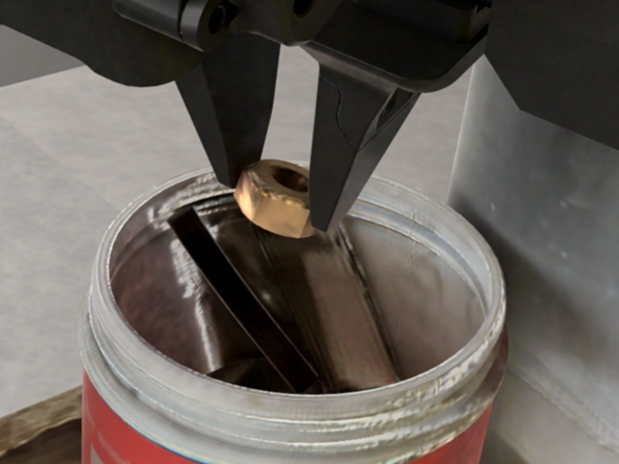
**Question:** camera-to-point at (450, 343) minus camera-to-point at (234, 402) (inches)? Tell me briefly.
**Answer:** Around 3.0 inches deeper.

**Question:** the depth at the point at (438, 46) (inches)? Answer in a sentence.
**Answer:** Its depth is about 10.0 inches.

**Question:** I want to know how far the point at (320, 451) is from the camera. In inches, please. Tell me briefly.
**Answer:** Somewhere near 12.5 inches.

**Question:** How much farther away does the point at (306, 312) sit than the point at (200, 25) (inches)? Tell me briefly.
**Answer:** Close to 7.9 inches.

